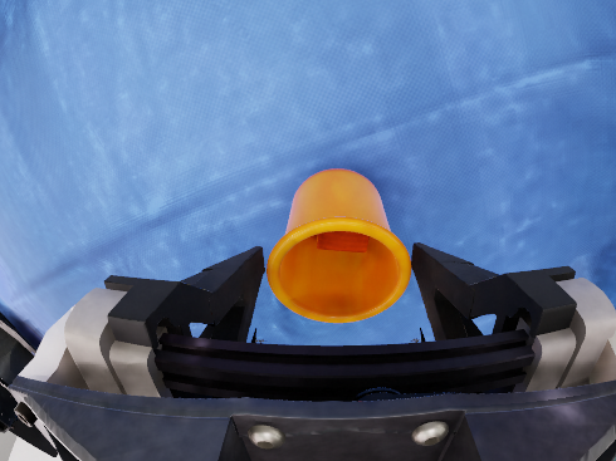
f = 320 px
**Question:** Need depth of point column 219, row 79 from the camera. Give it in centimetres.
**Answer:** 14.2 centimetres

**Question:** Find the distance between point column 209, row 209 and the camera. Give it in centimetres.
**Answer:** 18.9 centimetres

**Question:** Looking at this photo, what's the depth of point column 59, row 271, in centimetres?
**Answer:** 24.5 centimetres

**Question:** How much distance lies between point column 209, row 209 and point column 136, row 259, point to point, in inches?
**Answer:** 3.4 inches

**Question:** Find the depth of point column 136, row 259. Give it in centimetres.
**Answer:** 22.1 centimetres

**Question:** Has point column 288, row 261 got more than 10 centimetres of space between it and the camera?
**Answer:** yes

